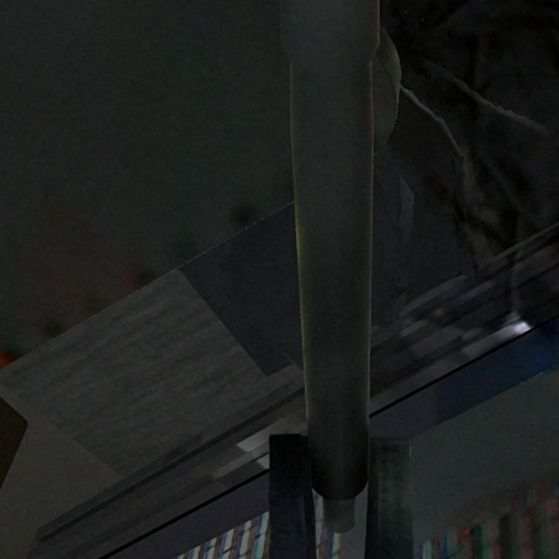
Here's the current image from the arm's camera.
Need depth of the spot at <257, 377> from the camera. (in metres)
Answer: approx. 1.55 metres
depth of the spot at <23, 363>
(in metres)
Answer: approx. 1.61 metres
How far does the spot at <53, 174> lie from the point of view of this shot (metres)?
Answer: approx. 0.28 metres
Which is farther from the spot the photo was taken from, the spot at <171, 387> or the spot at <129, 252>?
Answer: the spot at <171, 387>
